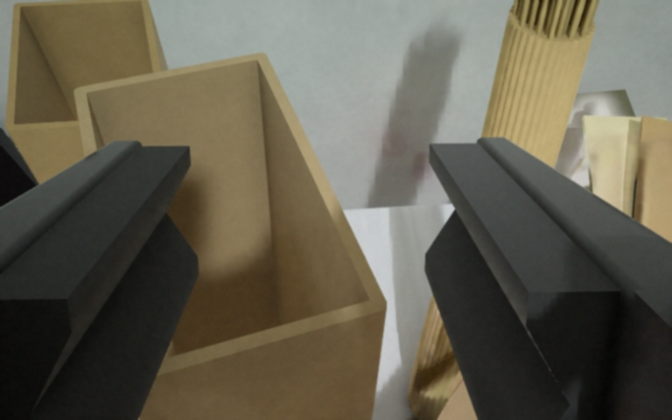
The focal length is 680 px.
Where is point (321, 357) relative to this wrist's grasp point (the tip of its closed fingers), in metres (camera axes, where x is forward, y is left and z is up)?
(0.030, -0.001, -0.030)

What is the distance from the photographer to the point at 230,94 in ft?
0.638

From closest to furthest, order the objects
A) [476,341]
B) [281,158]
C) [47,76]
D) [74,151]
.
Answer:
1. [476,341]
2. [281,158]
3. [74,151]
4. [47,76]

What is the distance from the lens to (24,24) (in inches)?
11.60

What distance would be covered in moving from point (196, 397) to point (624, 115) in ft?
1.702

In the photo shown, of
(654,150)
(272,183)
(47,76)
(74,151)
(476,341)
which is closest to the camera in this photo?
(476,341)

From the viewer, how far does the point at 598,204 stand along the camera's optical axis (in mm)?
74

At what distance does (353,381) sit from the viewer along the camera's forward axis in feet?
0.500

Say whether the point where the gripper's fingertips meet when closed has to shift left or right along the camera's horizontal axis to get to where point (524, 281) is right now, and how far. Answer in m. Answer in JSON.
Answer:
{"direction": "right", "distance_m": 0.020}

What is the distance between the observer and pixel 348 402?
6.27 inches

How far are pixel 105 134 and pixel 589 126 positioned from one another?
0.379 metres

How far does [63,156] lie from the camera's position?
25.4 centimetres

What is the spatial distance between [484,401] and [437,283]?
0.030 meters

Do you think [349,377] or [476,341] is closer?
[476,341]

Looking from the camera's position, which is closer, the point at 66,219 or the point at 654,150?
the point at 66,219

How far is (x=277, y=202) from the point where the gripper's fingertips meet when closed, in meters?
0.108

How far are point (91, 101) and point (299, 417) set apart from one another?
98 millimetres

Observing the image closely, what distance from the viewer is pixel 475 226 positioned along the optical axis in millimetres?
74

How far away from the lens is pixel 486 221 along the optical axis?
71mm

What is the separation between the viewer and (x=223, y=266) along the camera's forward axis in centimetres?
25.1

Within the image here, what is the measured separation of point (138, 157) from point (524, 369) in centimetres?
6.1

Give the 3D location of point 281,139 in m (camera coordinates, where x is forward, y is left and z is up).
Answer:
(0.184, 0.015, 0.019)

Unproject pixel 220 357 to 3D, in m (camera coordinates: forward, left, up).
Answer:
(0.127, 0.022, -0.027)

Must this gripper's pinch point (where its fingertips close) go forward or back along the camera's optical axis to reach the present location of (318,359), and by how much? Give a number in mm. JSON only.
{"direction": "forward", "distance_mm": 30}

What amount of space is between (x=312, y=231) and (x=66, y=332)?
12.0cm

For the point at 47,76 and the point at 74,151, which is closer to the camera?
the point at 74,151

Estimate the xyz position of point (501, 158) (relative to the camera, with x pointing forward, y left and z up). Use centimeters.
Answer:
(9.4, -2.3, 0.7)
